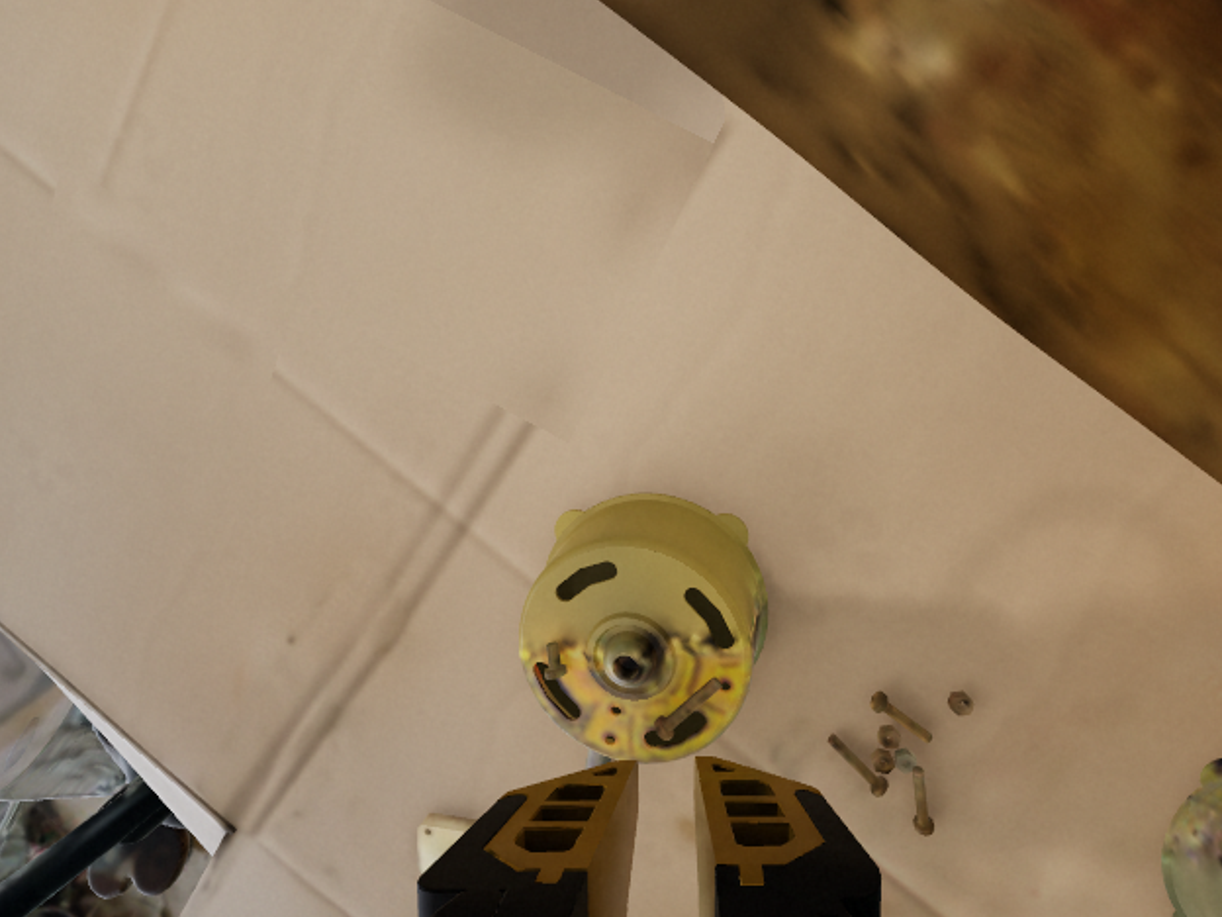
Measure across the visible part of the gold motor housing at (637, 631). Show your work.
True size ≈ 8.1 cm
Edges: (519, 631), (767, 631)
Size in pixels = 767 - 519 = 248 px
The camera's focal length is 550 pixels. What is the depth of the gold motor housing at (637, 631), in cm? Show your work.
Depth = focal length × true size / size in pixels = 550 × 8.1 / 248 = 18.0 cm
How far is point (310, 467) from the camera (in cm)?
21.6
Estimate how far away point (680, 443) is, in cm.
19.2
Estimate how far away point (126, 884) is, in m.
0.857
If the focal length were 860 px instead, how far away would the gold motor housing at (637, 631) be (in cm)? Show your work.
Depth = focal length × true size / size in pixels = 860 × 8.1 / 248 = 28.1 cm
